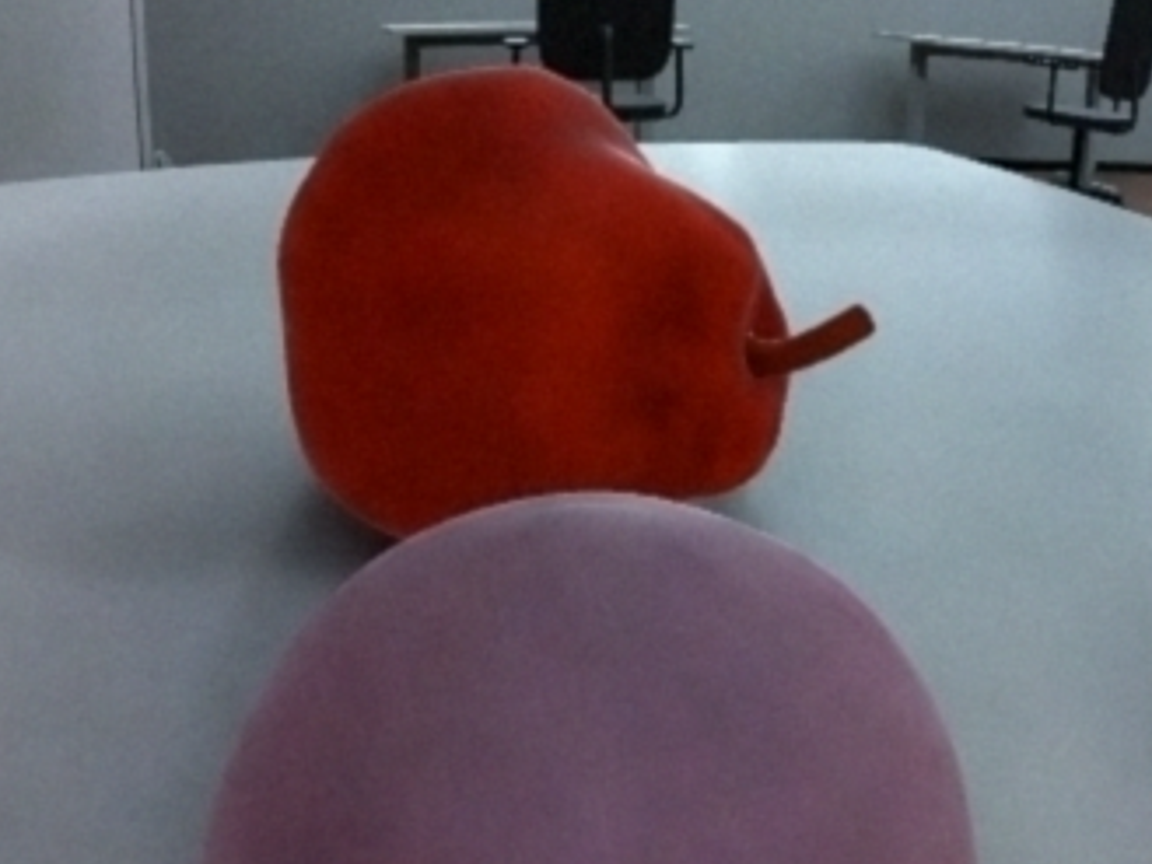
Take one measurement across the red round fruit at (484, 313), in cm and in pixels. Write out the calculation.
Real size: about 8.0 cm
Edge pixels: (306, 175), (719, 496)
Size in the image = sqrt((719 - 306)^2 + (496 - 175)^2) = 523 px
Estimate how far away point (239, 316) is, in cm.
27.7
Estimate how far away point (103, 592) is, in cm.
14.4
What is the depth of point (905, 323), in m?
0.270
